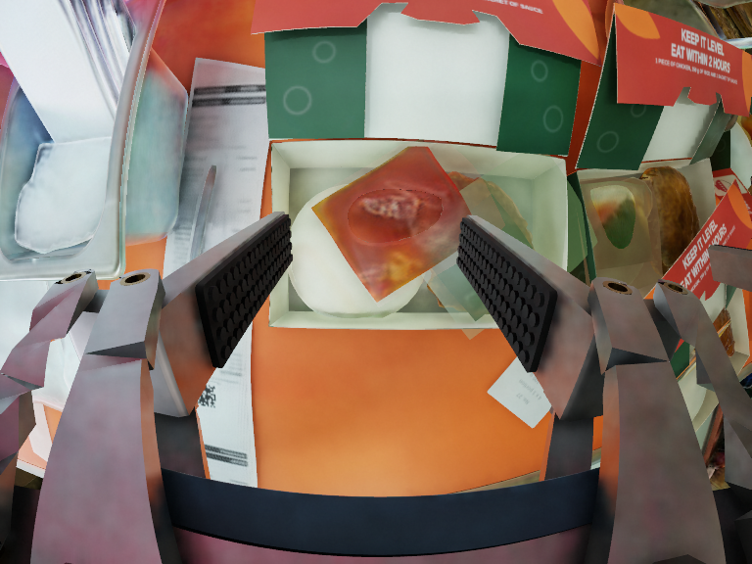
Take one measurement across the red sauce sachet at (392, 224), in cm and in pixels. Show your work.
True size ≈ 9.0 cm
Endpoints: (340, 258), (478, 172)
Size in pixels = √((478 - 340)² + (258 - 172)²) = 163 px
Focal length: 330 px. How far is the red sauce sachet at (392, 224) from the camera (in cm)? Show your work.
Depth = focal length · true size / size in pixels = 330 · 9.0 / 163 = 18.2 cm
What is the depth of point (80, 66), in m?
0.111
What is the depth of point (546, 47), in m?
0.122
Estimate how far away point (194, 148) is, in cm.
21.4
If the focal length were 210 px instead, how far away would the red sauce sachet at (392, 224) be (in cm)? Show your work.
Depth = focal length · true size / size in pixels = 210 · 9.0 / 163 = 11.6 cm
